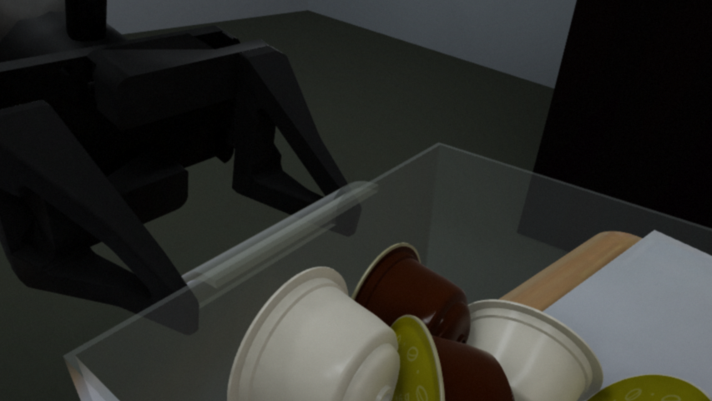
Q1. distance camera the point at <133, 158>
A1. Around 22 cm

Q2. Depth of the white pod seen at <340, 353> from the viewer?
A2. Around 14 cm

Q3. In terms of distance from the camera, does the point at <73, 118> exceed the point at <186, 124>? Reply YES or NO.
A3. NO

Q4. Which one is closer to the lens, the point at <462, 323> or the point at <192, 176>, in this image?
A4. The point at <462, 323>

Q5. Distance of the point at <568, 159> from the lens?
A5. Around 124 cm

